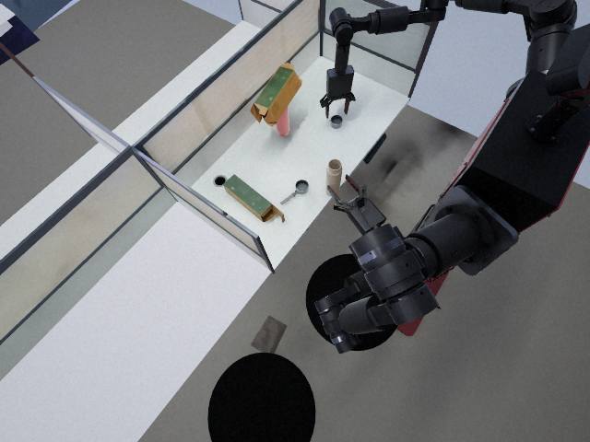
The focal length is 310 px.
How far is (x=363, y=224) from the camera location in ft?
3.464

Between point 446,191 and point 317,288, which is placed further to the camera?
point 317,288

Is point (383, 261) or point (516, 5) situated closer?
point (383, 261)

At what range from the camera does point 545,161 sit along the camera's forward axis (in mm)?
605

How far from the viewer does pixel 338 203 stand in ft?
3.619

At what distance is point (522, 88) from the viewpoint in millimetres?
681

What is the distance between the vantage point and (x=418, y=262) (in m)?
0.552

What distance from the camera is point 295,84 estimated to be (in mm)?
1209

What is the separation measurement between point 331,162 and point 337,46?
1.242 ft

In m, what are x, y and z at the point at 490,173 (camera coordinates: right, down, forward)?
(0.378, -0.092, 0.601)

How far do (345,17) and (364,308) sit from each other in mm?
893

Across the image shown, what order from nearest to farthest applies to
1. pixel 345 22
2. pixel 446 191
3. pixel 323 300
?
pixel 446 191 < pixel 323 300 < pixel 345 22

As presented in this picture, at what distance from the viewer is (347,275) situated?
1.418 metres

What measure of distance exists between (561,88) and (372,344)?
1101 millimetres

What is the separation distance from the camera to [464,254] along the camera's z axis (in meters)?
0.594

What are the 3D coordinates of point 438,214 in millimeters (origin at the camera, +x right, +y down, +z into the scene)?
(314, -15, 683)

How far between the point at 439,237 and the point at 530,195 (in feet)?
0.618

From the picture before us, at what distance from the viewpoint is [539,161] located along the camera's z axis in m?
0.606

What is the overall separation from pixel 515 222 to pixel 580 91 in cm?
26.0

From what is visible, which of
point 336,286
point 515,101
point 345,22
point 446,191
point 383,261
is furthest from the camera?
point 336,286

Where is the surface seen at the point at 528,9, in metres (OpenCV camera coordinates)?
(0.597, -0.541, 0.797)

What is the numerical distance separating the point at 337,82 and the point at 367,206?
476mm
